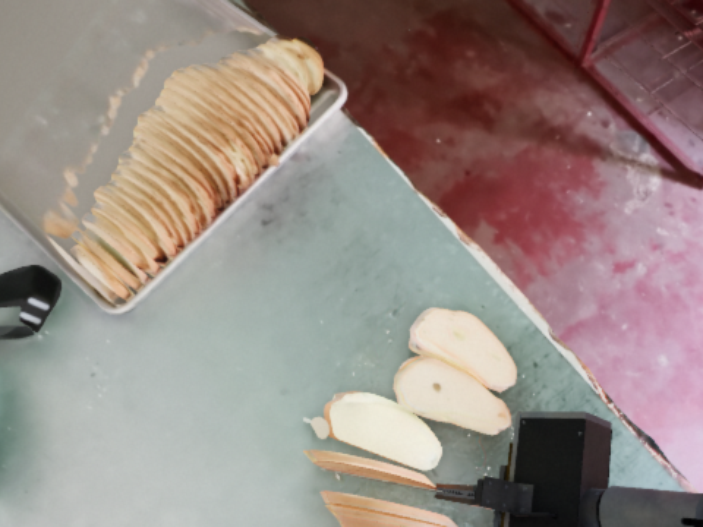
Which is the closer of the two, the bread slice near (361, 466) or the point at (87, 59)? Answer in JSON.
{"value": "bread slice near (361, 466)"}
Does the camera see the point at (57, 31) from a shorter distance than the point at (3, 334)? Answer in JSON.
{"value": false}
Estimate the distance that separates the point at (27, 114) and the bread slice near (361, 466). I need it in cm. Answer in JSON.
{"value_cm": 69.5}
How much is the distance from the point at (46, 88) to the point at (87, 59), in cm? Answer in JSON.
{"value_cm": 7.2}
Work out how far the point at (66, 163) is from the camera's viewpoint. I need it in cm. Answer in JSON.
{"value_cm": 98.9}
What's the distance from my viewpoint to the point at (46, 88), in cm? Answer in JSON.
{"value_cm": 104.4}
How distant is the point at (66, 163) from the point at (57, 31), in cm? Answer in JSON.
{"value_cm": 23.7}
